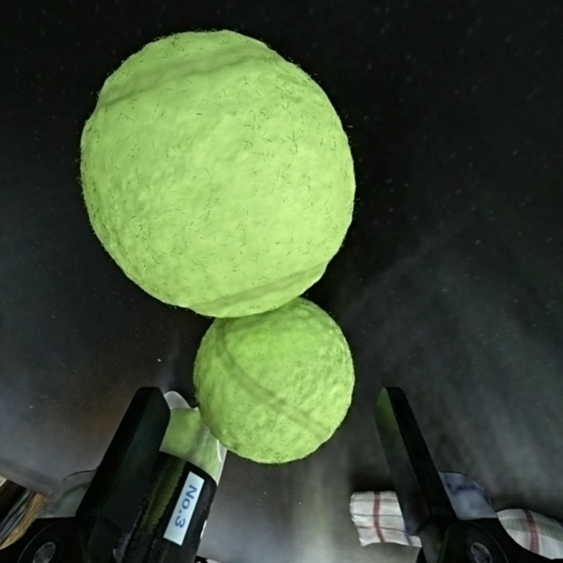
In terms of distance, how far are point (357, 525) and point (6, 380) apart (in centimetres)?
39.8

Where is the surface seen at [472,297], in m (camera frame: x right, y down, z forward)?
(0.085, 0.007, 0.113)

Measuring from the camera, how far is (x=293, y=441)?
0.271 feet

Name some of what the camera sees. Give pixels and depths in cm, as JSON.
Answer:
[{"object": "tennis ball", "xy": [273, 359], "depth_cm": 8.2}]

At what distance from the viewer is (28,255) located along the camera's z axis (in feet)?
0.493

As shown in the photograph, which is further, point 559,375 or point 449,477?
point 559,375

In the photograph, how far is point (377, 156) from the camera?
9.0 centimetres

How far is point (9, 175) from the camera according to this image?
12.2 centimetres

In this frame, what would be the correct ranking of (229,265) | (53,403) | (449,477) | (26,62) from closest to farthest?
(229,265) < (449,477) < (26,62) < (53,403)

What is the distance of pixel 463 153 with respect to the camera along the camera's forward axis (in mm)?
85

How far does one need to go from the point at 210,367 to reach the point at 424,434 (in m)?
0.170

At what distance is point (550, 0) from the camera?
0.064m

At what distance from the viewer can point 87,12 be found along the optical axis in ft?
0.270

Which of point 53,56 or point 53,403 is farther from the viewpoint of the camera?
point 53,403

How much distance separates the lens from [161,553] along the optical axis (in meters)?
0.131

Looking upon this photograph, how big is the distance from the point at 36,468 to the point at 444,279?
67.5 cm

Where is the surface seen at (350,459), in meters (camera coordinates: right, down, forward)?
(0.058, 0.151, 0.216)

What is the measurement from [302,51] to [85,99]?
0.084 m
